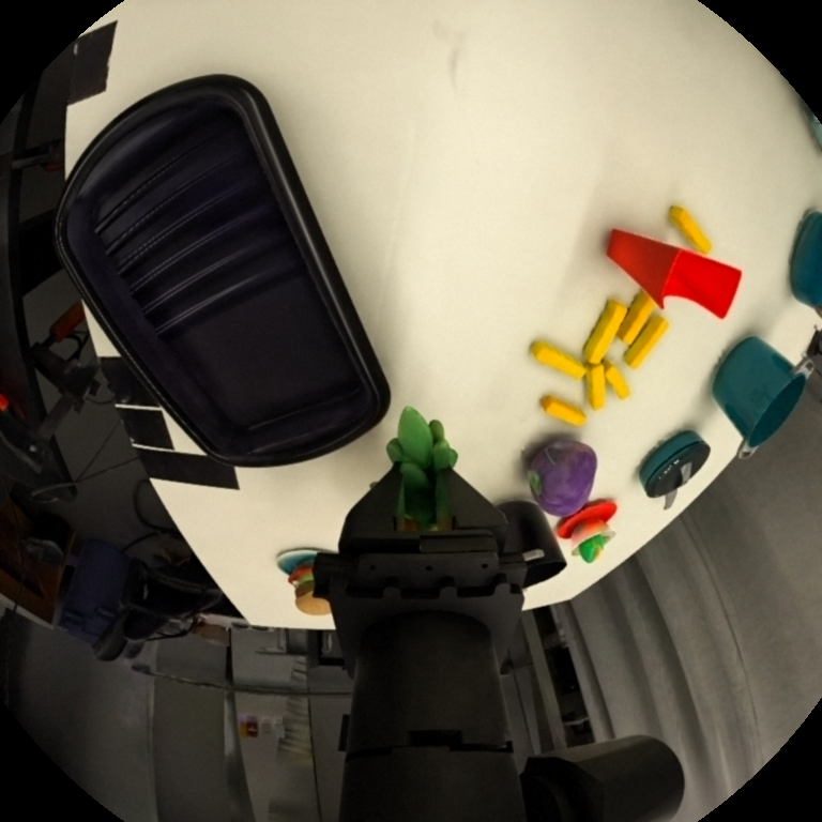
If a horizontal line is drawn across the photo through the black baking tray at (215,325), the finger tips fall below it.
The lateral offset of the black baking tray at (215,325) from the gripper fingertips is 13 cm to the left.
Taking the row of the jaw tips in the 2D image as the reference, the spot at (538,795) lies below it.
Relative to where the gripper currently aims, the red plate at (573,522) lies 23 cm to the right and 21 cm down.
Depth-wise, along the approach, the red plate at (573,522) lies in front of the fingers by 19 cm.
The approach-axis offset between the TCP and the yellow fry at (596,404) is 7 cm.
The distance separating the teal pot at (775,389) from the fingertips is 36 cm.
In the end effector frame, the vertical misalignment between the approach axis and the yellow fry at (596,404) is 1 cm up.
